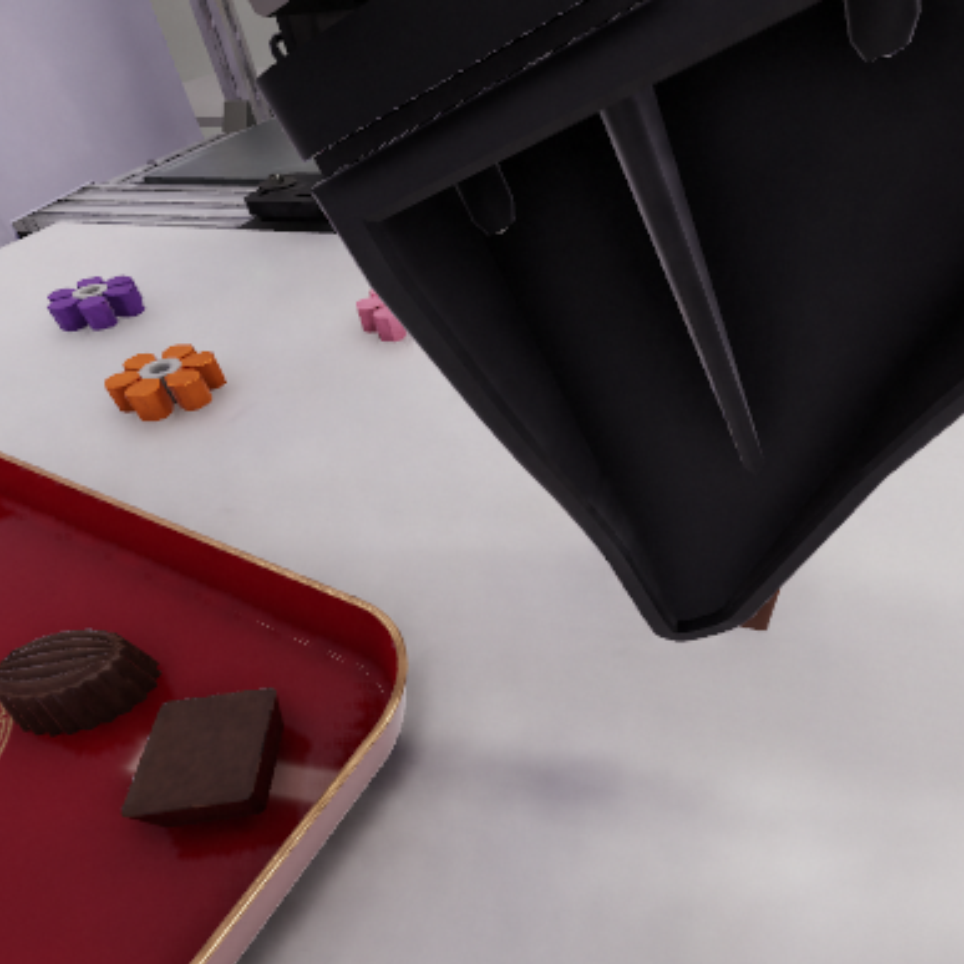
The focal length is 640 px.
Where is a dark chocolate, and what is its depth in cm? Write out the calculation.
Location: (175, 778)
Opposite edges: (193, 697), (210, 822)
Span in the image = √((210 − 193)² + (822 − 697)²) = 126 px
Real span ≈ 3.0 cm
Distance from the camera = focal length × real span / span in the image = 640 × 3.0 / 126 = 15.2 cm
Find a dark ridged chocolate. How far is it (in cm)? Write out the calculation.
Location: (51, 703)
Opposite edges: (63, 633), (87, 729)
Span in the image = √((87 − 63)² + (729 − 633)²) = 99 px
Real span ≈ 2.6 cm
Distance from the camera = focal length × real span / span in the image = 640 × 2.6 / 99 = 16.8 cm
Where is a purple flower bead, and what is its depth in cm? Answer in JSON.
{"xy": [108, 302], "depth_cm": 34.5}
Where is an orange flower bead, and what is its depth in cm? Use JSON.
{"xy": [168, 379], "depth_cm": 27.7}
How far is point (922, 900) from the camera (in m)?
0.135
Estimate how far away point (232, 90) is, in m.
0.682
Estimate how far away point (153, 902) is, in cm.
13.7
